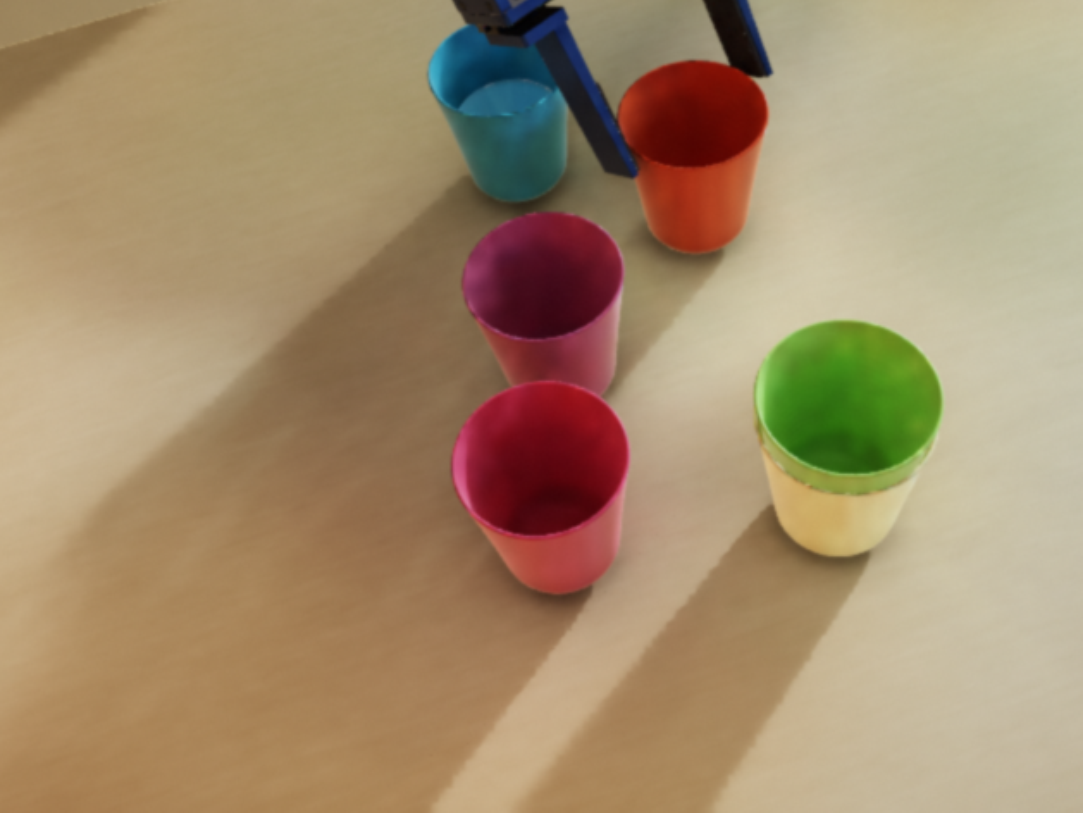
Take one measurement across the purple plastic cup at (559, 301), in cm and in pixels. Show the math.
Physical size ≈ 7.4 cm
Edge pixels: (463, 292), (619, 307)
Size in the image = √((619 − 463)² + (307 − 292)²) = 157 px
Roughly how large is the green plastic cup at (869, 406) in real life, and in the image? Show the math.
Physical size ≈ 7.7 cm
Edge pixels: (755, 406), (943, 406)
Size in the image = 943 − 755 = 188 px
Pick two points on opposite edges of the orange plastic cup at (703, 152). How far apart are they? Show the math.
Physical size ≈ 10.1 cm
Edge pixels: (677, 62), (730, 242)
Size in the image = √((730 − 677)² + (242 − 62)²) = 188 px
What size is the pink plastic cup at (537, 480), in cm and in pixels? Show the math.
Physical size ≈ 9.5 cm
Edge pixels: (524, 583), (550, 380)
Size in the image = √((550 − 524)² + (583 − 380)²) = 205 px
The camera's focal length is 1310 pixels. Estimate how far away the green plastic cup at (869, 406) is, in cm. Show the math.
Depth = focal length × physical size ÷ size in the image = 1310 × 7.7 ÷ 188 = 53.7 cm
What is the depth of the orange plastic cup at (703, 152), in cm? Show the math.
Depth = focal length × physical size ÷ size in the image = 1310 × 10.1 ÷ 188 = 70.4 cm
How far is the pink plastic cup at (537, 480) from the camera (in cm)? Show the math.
Depth = focal length × physical size ÷ size in the image = 1310 × 9.5 ÷ 205 = 60.7 cm
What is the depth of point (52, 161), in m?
0.822
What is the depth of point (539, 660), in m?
0.597
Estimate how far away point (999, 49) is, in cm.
78.6
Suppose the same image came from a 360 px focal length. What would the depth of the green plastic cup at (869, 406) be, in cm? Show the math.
Depth = focal length × physical size ÷ size in the image = 360 × 7.7 ÷ 188 = 14.7 cm
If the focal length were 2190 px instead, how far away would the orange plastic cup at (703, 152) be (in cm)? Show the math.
Depth = focal length × physical size ÷ size in the image = 2190 × 10.1 ÷ 188 = 117.7 cm
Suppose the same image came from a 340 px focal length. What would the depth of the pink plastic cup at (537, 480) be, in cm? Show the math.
Depth = focal length × physical size ÷ size in the image = 340 × 9.5 ÷ 205 = 15.8 cm
